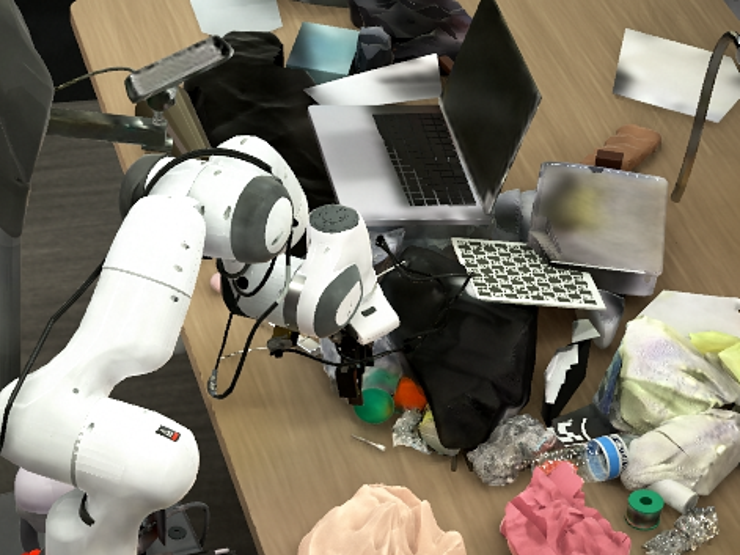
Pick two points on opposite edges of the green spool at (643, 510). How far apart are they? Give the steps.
Physical size ~ 5.7 cm
Edges: (639, 529), (648, 490)
Size in the image = sqrt((648 - 639)**2 + (529 - 490)**2) = 40 px
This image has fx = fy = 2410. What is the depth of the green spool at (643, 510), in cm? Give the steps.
Depth = focal length * physical size / size in the image = 2410 * 5.7 / 40 = 343.4 cm
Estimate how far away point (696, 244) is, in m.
3.933
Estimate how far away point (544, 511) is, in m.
3.266
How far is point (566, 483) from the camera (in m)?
3.330
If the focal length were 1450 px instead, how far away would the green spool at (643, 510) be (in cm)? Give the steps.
Depth = focal length * physical size / size in the image = 1450 * 5.7 / 40 = 206.6 cm
